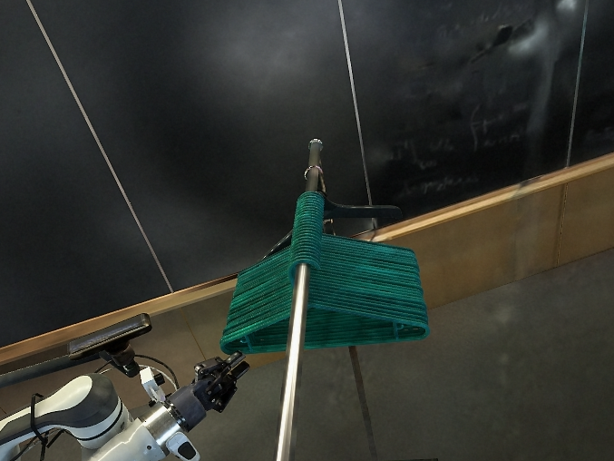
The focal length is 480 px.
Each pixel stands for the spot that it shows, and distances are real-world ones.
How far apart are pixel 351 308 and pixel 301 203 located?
0.237 m

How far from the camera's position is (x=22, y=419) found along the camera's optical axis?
2.752ft

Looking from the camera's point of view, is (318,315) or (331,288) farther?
(318,315)

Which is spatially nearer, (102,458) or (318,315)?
(102,458)

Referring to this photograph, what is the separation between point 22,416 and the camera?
84.3 centimetres

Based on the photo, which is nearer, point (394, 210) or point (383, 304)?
point (383, 304)

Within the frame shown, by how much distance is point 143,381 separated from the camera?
92.1 cm

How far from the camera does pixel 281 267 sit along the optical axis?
1.057 m

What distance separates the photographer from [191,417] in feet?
2.920

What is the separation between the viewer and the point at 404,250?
1088mm

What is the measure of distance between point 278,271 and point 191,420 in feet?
1.125

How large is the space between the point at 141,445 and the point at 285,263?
0.447 meters

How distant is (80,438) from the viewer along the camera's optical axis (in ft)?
2.794

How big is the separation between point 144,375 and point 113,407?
86 mm

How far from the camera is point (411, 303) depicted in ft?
3.121

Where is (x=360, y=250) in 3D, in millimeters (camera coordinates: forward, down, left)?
(1056, 46, -117)

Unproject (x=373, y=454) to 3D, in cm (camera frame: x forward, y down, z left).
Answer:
(193.1, 89.3, -26.4)

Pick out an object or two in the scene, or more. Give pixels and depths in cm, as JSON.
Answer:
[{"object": "black hanger", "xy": [332, 211], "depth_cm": 118.7}, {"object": "green hanger", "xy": [396, 338], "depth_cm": 94.1}, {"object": "metal clothing rack", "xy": [289, 395], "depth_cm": 62.8}]
